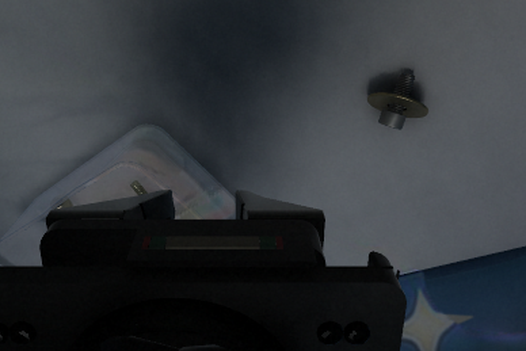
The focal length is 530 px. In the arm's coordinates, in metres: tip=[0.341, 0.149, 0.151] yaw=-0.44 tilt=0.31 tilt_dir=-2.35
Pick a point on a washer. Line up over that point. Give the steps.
Washer: at (412, 105)
Where the gripper would land: (233, 79)
Offset right in the image ≈ 0.094 m
Offset up in the image ≈ 0.004 m
Image right, in the arm's axes = (cos(yaw), sin(yaw)) = (cos(-0.44), sin(-0.44)) = (0.905, -0.426)
Image up, in the arm's axes = (-sin(yaw), cos(yaw)) = (0.426, 0.905)
Move = offset right · image right + offset up · image up = 0.094 · (0.905, -0.426) + 0.004 · (0.426, 0.905) = (0.087, -0.036) m
Target = tip + move = (0.341, 0.149) + (0.087, -0.036) = (0.428, 0.113) m
Distance to move = √(0.087² + (-0.036)²) = 0.094 m
Lined up to begin with (within 0.02 m)? 0.094 ≥ 0.02, so no
